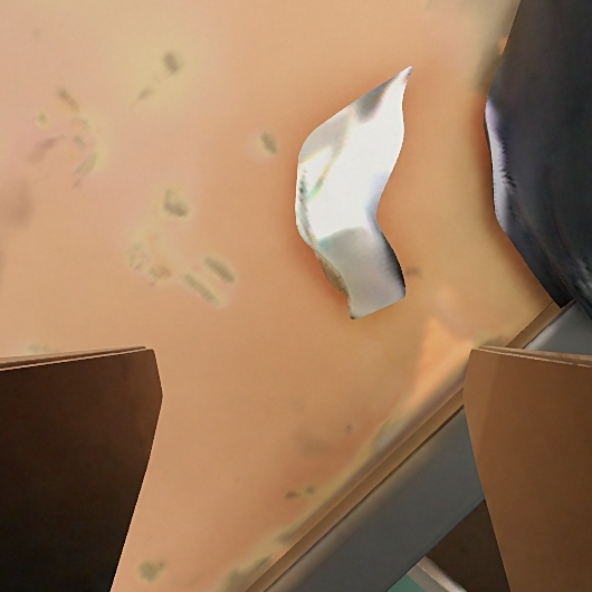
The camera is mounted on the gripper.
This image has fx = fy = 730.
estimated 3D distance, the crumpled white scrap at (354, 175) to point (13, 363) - 13.9 cm
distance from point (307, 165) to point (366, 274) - 3.4 cm
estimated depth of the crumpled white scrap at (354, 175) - 19.7 cm
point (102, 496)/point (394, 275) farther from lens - point (394, 275)
